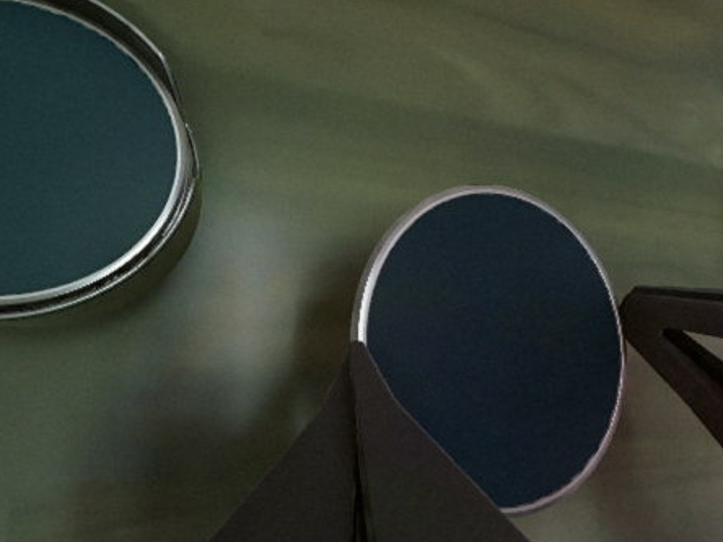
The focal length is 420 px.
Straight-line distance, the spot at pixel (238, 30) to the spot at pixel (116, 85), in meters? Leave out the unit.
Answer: 0.084
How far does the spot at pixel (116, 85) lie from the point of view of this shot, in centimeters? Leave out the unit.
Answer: 14.6
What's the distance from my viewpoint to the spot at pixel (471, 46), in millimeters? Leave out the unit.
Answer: 256
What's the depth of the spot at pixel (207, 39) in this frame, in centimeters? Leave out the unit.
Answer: 19.9
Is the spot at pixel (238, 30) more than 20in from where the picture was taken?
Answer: No
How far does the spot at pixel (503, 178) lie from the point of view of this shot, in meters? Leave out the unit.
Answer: 0.249
